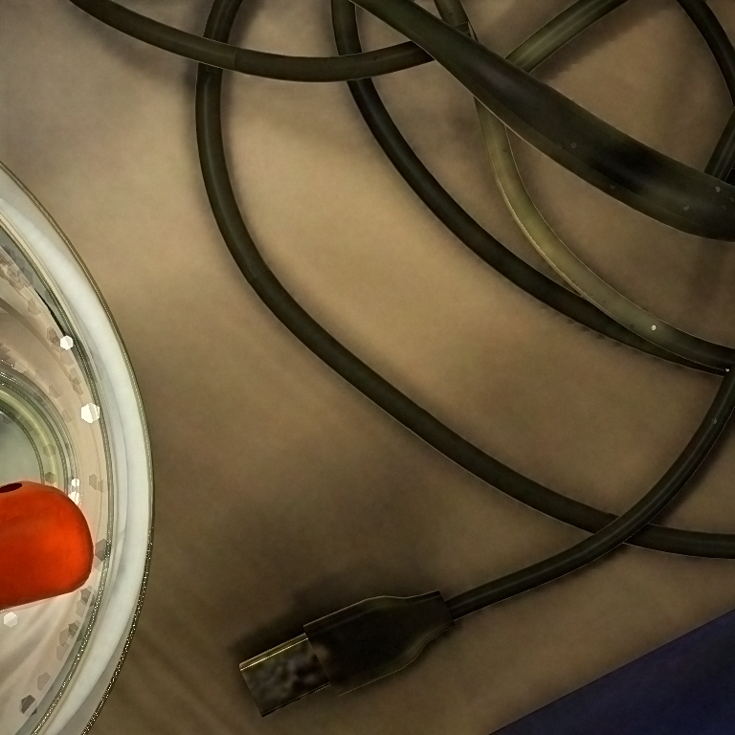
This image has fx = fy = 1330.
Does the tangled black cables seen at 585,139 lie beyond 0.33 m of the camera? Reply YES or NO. NO
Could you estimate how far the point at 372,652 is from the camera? Close to 0.264 m.
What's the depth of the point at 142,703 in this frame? The camera is 0.271 m from the point at 142,703.
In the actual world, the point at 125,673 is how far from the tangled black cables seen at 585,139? About 0.141 m apart.
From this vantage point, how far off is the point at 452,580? Around 0.274 m.
